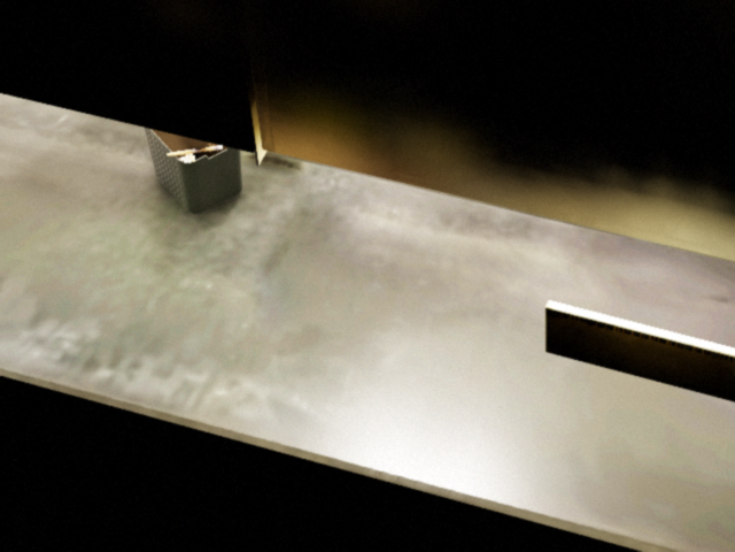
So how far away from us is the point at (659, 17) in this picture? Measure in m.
approximately 2.88 m

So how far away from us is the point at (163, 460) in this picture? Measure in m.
approximately 3.90 m

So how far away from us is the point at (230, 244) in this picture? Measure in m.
approximately 4.03 m

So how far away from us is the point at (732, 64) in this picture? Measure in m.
approximately 2.88 m

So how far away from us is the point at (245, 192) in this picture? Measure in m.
approximately 4.10 m

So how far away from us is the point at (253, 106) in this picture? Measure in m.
approximately 3.25 m

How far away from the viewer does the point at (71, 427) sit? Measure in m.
approximately 3.93 m

